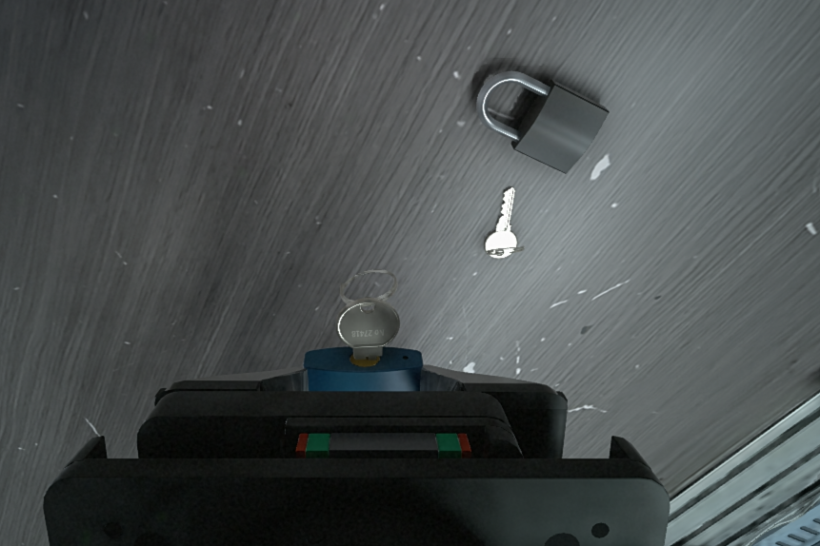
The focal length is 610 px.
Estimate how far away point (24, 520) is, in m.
0.448
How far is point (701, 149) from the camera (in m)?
0.276
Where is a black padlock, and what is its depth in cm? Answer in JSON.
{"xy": [556, 139], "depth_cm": 26.0}
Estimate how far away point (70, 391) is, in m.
0.370
